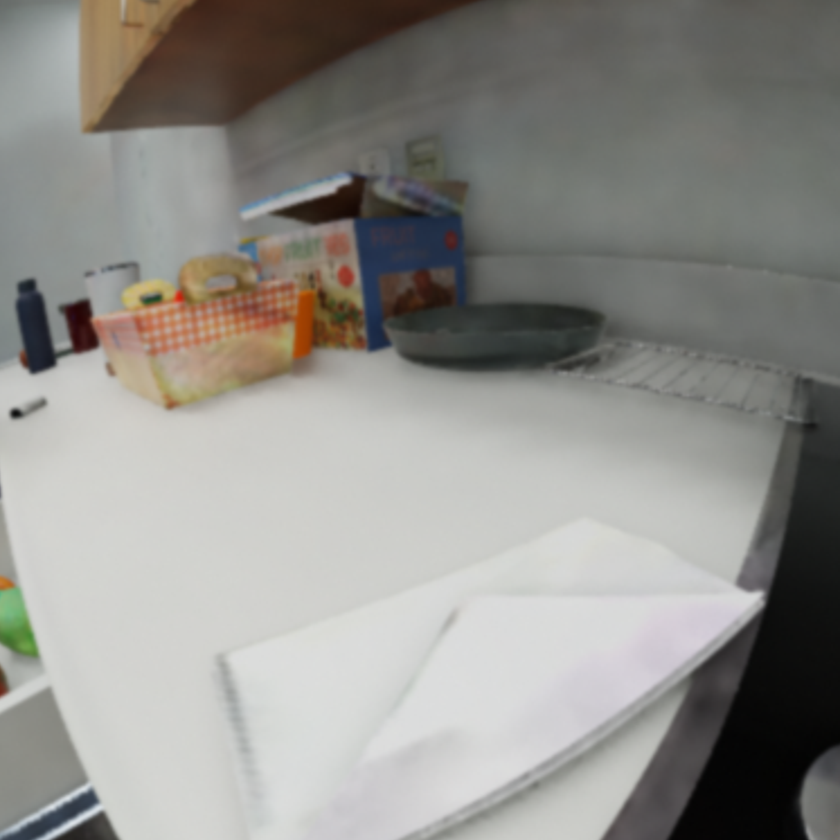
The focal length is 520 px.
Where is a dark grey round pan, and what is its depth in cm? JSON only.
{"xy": [575, 332], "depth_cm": 43.8}
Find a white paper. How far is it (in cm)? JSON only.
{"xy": [525, 649], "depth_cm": 13.4}
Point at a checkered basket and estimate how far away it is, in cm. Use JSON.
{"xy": [215, 334], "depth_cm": 44.7}
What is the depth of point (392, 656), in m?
0.150
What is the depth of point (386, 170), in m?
0.718
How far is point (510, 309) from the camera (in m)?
0.638
